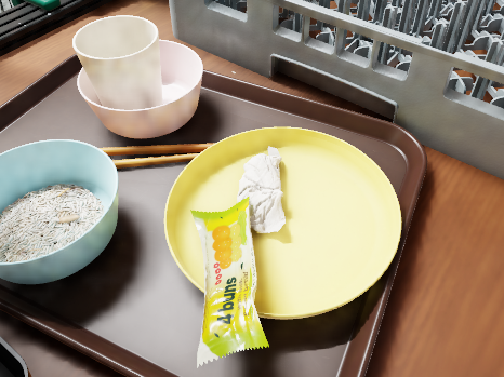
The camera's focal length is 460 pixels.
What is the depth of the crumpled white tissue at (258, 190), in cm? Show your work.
True span ≈ 3.5 cm
Edge pixels: (239, 191), (281, 189)
Apparent span = √((281 − 239)² + (191 − 189)²) = 42 px
Depth = focal length × true span ÷ apparent span = 460 × 3.5 ÷ 42 = 38.3 cm
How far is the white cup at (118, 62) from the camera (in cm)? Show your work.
True span ≈ 6.7 cm
Edge pixels: (82, 65), (159, 60)
Apparent span = √((159 − 82)² + (65 − 60)²) = 77 px
Depth = focal length × true span ÷ apparent span = 460 × 6.7 ÷ 77 = 40.0 cm
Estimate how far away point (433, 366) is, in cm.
30.4
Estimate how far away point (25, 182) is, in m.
0.39
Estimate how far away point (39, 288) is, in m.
0.34
